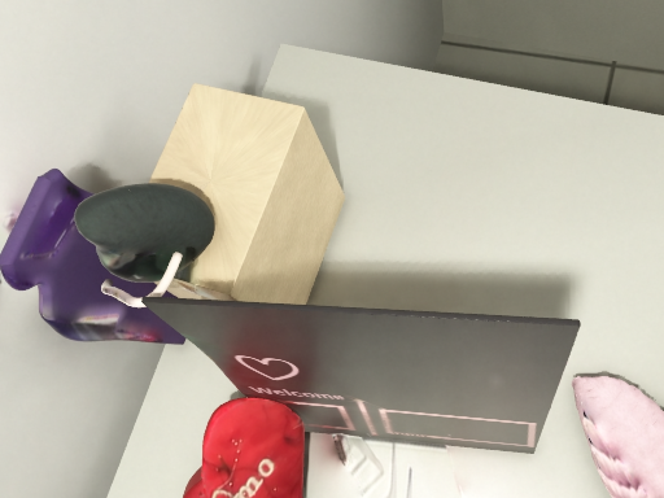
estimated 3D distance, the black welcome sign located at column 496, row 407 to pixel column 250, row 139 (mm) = 236
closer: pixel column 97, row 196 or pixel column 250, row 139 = pixel column 97, row 196
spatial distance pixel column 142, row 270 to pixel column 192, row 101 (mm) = 138
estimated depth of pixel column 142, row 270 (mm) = 396
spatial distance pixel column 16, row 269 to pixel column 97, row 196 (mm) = 59
